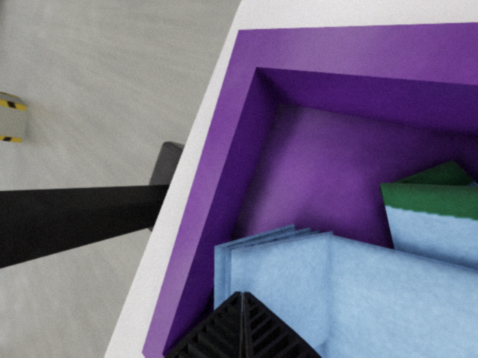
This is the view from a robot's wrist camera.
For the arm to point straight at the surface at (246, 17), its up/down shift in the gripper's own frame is 9.1 inches up.
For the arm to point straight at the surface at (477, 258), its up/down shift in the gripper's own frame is 1.0 inches up.
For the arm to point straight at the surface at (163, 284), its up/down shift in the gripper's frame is 0.9 inches down.
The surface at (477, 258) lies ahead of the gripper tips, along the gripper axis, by 0.3 inches.
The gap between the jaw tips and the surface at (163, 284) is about 3.8 inches.
